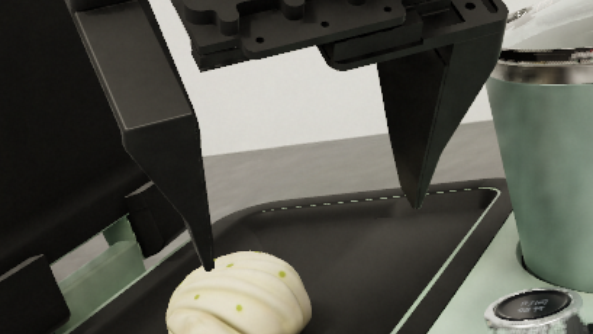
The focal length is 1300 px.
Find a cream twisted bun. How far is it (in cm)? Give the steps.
Location: (251, 321)
Opposite edges: (167, 324), (305, 289)
Apparent size = sqrt((305 - 167)**2 + (324 - 289)**2) = 142 px
Actual size ~ 5.5 cm
Distance from the camera = focal length * actual size / apparent size = 1300 * 5.5 / 142 = 50.4 cm
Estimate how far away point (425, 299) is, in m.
0.502
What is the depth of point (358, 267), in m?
0.584
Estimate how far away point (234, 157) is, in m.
1.082
